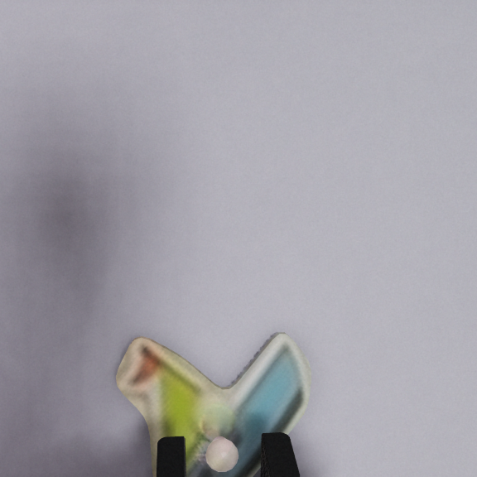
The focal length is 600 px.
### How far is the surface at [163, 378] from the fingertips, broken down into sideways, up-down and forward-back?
1.8 centimeters left, 1.5 centimeters up and 2.2 centimeters forward

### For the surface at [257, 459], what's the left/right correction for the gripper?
1.2 centimeters right

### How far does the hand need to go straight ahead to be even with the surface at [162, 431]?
1.7 centimeters

